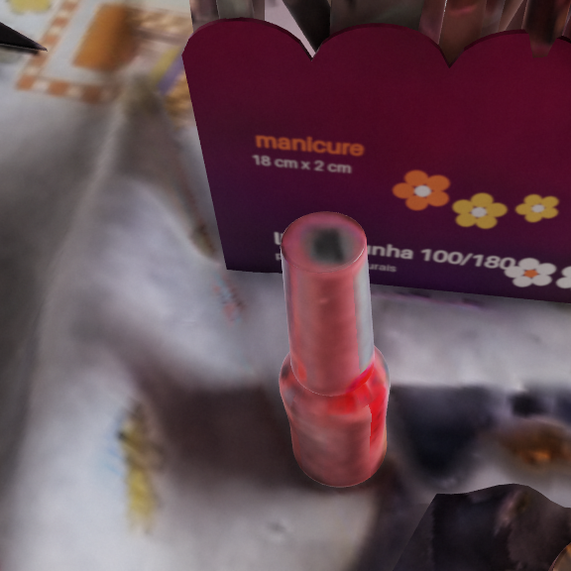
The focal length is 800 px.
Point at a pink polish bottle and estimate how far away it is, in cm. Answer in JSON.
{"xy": [348, 430], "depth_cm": 16.0}
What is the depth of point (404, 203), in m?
0.185
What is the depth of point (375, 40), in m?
0.149
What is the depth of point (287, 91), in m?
0.163
